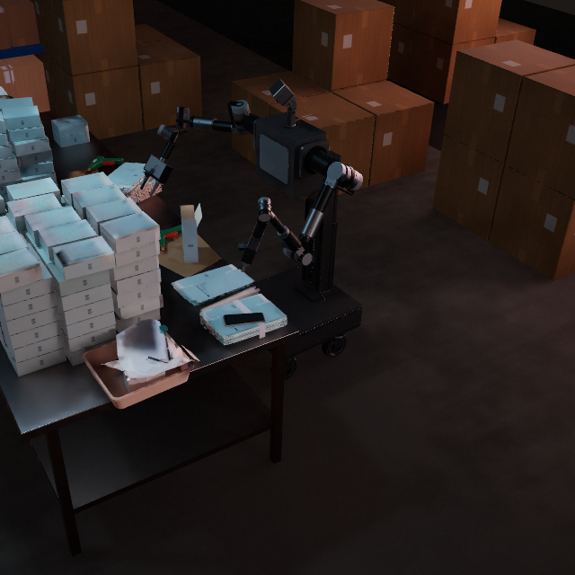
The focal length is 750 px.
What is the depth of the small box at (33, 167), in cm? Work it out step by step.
Real size ≈ 16.8 cm
Edges: (19, 170), (52, 165)
Size in the image = sqrt((52 - 19)^2 + (170 - 165)^2) = 33 px
Depth = focal length * real size / size in the image = 750 * 16.8 / 33 = 381.8 cm
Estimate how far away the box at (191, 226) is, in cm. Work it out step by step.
Real size ≈ 26.9 cm
Edges: (190, 204), (194, 262)
Size in the image = sqrt((194 - 190)^2 + (262 - 204)^2) = 58 px
Depth = focal length * real size / size in the image = 750 * 26.9 / 58 = 347.8 cm
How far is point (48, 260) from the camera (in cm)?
280.3
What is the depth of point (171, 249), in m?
3.630
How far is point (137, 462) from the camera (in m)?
3.206
